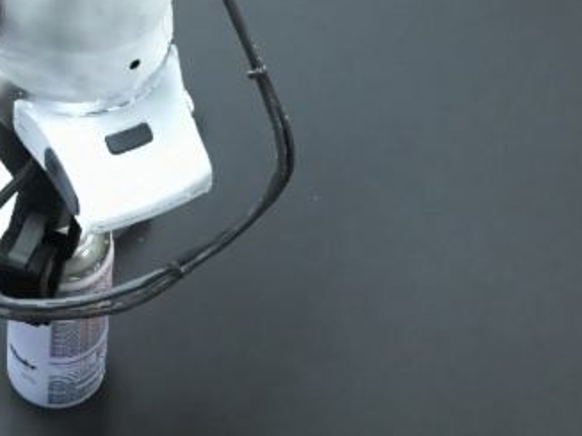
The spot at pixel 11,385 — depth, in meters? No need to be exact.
About 1.9 m
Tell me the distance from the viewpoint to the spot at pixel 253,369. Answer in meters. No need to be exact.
About 1.9 m
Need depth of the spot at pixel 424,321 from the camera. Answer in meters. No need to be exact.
About 1.9 m
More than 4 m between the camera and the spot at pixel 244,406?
Nope
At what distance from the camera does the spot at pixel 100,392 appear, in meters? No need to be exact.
About 1.9 m
